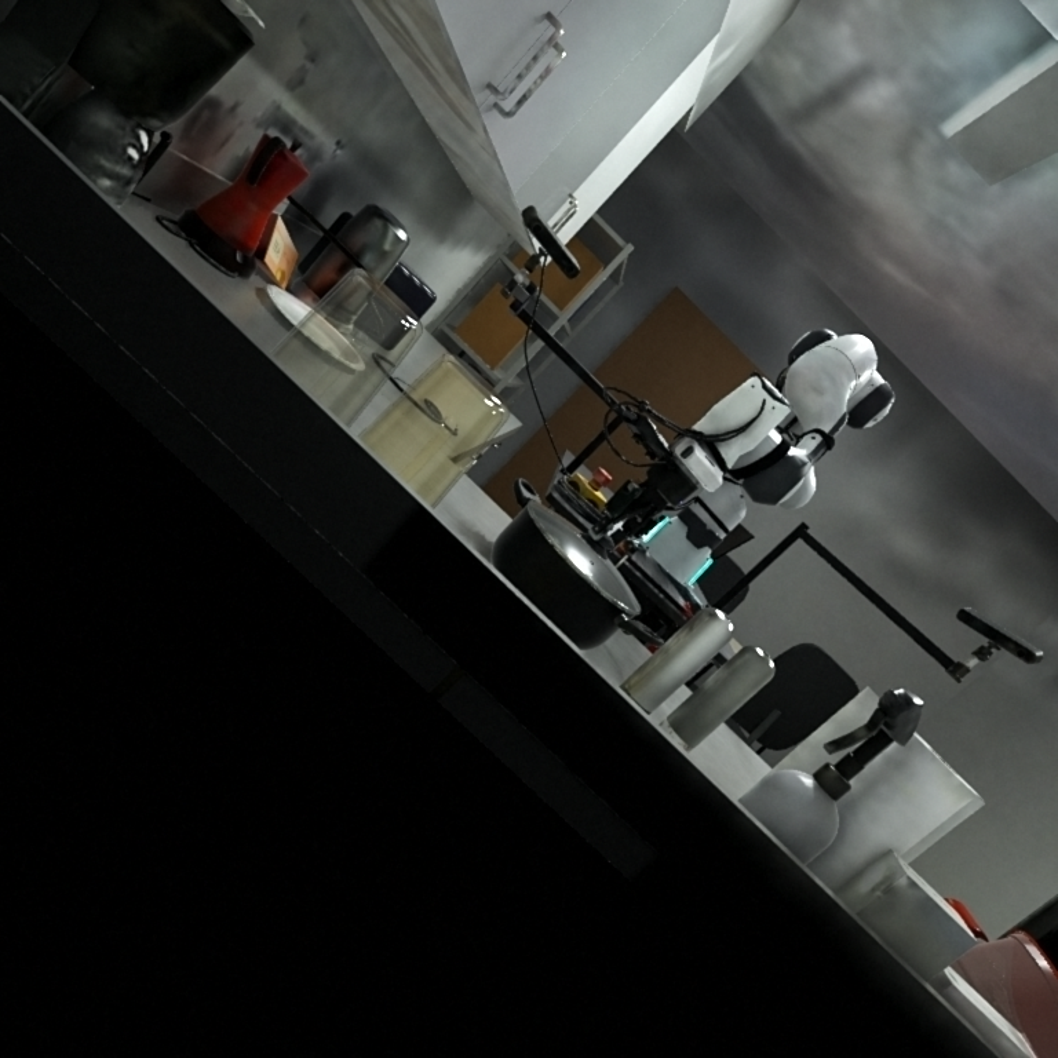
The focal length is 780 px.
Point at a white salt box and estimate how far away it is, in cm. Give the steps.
Pixel: (886, 898)
Endpoints: (884, 941), (933, 890)
Apparent span = sqrt((933 - 884)^2 + (941 - 890)^2) = 71 px
True span: about 8.1 cm
Depth = focal length * true span / apparent span = 780 * 8.1 / 71 = 89.0 cm
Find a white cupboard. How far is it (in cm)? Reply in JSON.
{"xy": [568, 161], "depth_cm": 192.0}
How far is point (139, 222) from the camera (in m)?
1.195
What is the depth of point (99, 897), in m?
0.918
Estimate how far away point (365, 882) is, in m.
0.886
